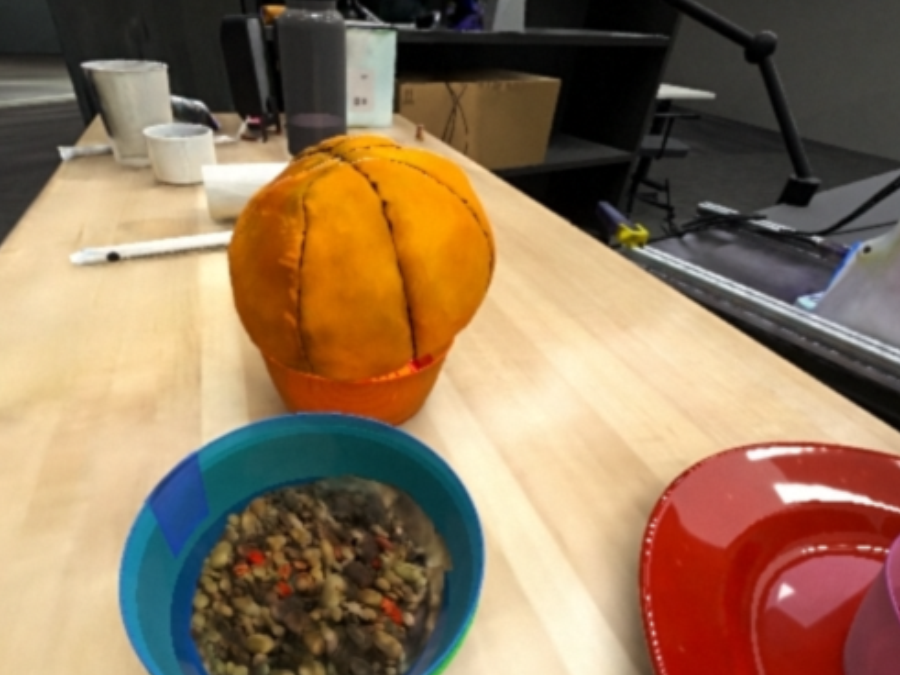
Edge to edge, the plush pumpkin spans 4.9 inches.
In this photo, of the plush pumpkin and the dark grey water bottle at (310, 101), the one closer to the camera is the plush pumpkin.
The tall cup lies at roughly 24.1 inches from the camera.
